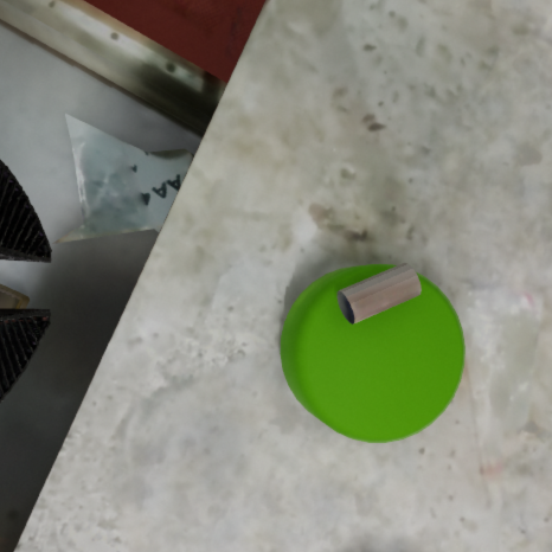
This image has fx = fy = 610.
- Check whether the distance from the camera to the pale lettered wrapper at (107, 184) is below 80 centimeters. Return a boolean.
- True
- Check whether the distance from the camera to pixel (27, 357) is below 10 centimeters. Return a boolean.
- False
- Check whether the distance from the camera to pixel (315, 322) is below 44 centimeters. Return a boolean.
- True
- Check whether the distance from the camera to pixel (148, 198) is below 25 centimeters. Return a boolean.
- False
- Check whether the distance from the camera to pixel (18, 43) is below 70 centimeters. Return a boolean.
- True
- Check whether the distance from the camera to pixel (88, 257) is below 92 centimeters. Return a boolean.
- True
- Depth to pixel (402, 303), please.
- ~21.2 centimeters
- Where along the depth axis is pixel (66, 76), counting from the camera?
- ~43.2 centimeters
